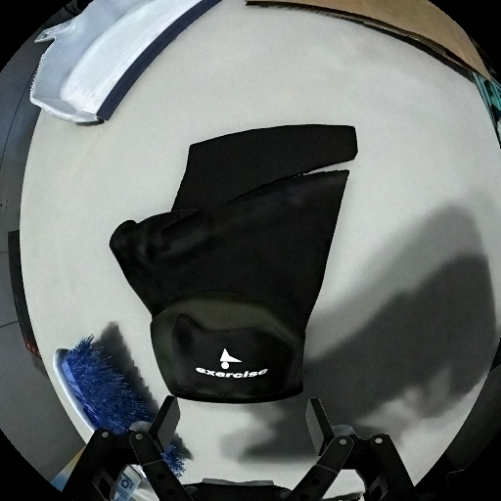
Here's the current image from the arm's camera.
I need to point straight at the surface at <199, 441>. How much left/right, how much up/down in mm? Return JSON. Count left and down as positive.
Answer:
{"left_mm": 45, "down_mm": 83}
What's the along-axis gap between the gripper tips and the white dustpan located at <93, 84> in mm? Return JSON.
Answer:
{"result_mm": 21}
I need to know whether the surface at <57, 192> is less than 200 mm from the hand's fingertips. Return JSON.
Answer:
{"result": false}
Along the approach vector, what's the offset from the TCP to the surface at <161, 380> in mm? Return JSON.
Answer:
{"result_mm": 17}
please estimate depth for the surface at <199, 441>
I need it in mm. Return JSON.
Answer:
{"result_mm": 143}
